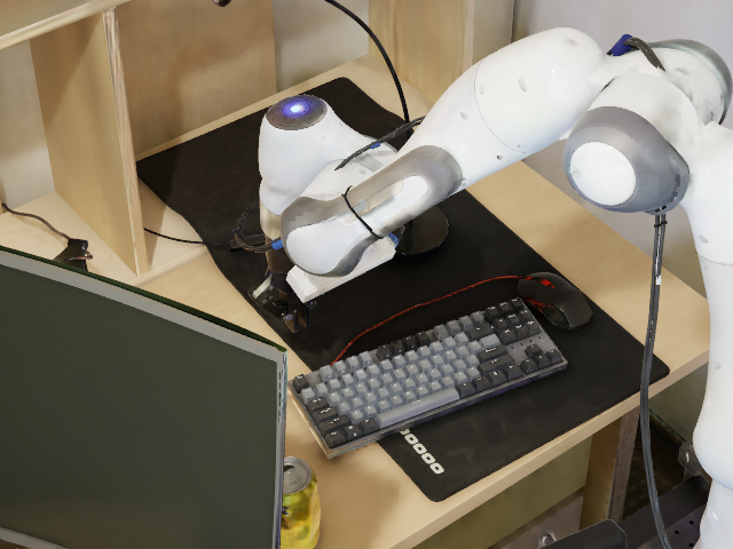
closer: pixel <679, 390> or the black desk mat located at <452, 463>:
The black desk mat located at <452, 463>.
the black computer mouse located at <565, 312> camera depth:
2.22 m.
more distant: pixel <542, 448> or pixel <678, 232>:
Pixel <678, 232>.
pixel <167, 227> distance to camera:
2.37 m.
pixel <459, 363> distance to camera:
2.15 m.
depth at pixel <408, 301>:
2.28 m.
